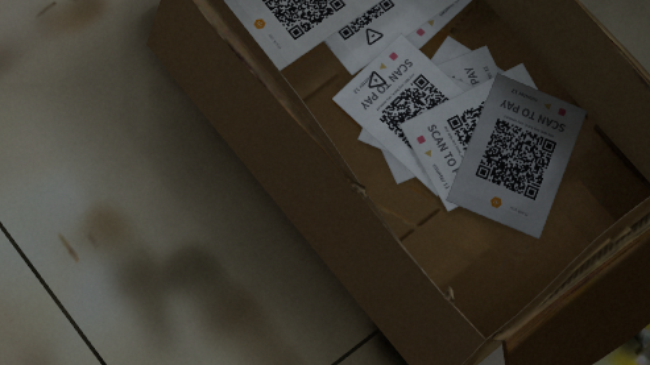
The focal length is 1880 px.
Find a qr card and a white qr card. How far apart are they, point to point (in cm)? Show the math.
Qr card: pixel (285, 19), depth ≈ 195.7 cm
White qr card: pixel (521, 123), depth ≈ 195.0 cm
Difference across the image ≈ 26.9 cm
Depth difference = 195.7 − 195.0 = 0.7 cm
Straight-line distance = √(difference across the image² + depth difference²) = √(26.9² + 0.7²) = 26.9 cm
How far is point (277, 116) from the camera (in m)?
1.759
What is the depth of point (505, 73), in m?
1.969
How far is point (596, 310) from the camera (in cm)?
177.2
